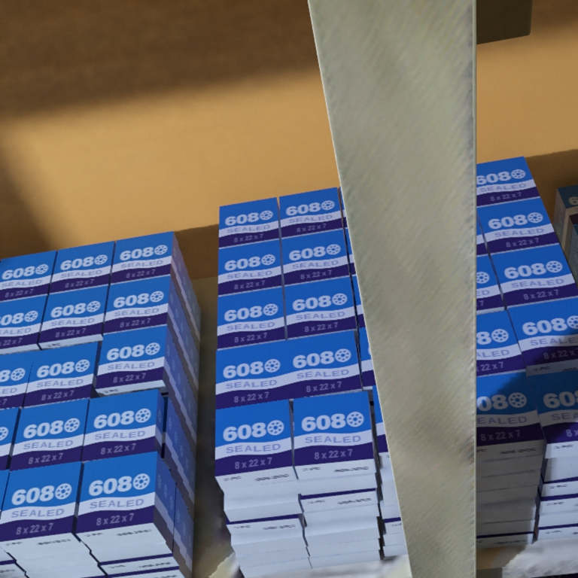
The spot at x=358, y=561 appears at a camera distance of 489 millimetres.
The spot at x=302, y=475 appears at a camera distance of 430 millimetres.
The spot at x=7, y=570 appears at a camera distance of 477 millimetres.
